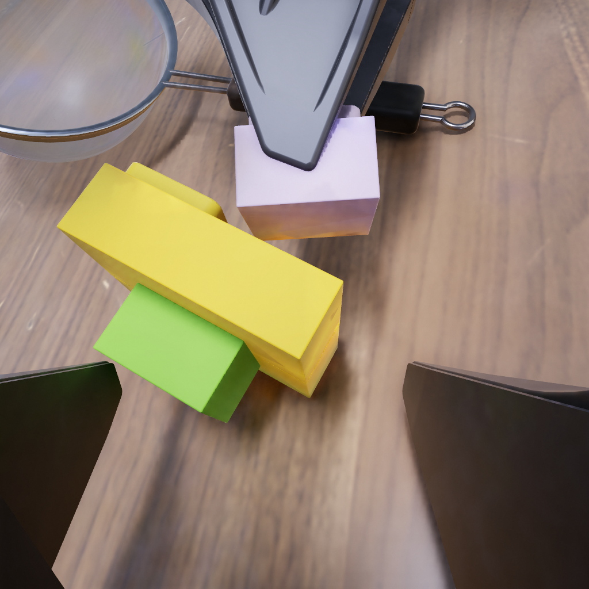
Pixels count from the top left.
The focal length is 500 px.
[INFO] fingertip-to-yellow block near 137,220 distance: 50 mm
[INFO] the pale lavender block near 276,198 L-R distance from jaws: Right 5 mm
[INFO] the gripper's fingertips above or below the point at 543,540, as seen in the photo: Above
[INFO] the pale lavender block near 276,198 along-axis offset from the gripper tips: 10 mm
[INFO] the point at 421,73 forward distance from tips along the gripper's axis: 173 mm
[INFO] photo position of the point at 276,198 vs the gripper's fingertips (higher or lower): Higher
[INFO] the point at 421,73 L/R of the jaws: Right
